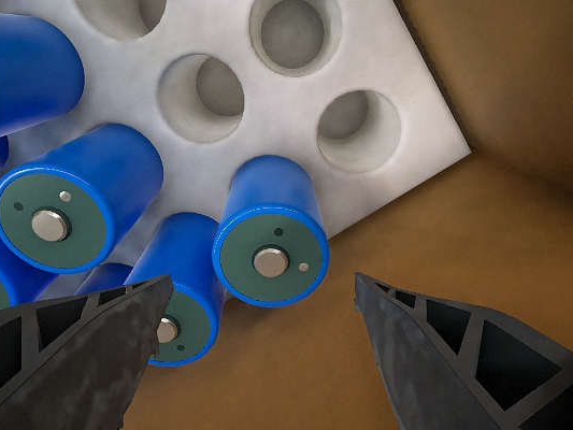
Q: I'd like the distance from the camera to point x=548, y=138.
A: 4.4 inches
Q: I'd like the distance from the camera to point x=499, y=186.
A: 5.7 inches
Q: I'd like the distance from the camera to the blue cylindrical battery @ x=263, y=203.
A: 4.9 inches
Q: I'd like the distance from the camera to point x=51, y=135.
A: 6.7 inches
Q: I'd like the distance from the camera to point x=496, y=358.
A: 2.4 inches
